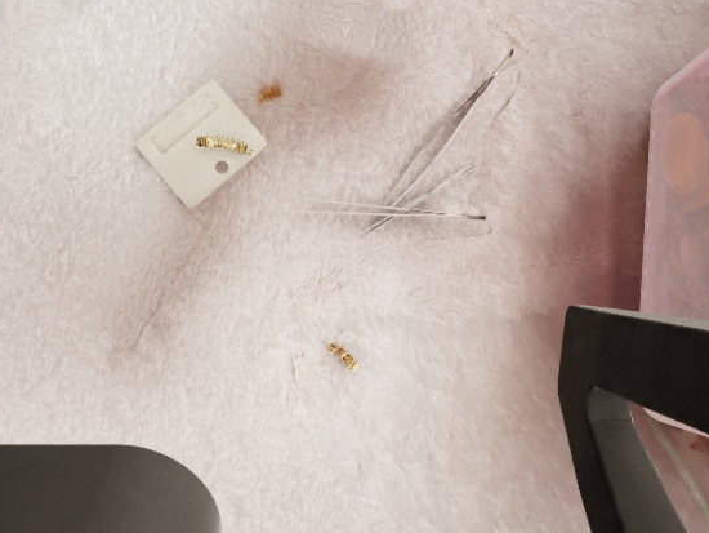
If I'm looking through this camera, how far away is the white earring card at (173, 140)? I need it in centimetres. That's 42.4 cm.
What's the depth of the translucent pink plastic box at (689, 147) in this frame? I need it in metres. 0.379 m.
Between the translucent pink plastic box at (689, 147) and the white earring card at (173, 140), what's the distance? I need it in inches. Best guess: 8.9 in.
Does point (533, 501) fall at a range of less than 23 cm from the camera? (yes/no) No
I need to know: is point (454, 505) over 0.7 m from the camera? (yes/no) No
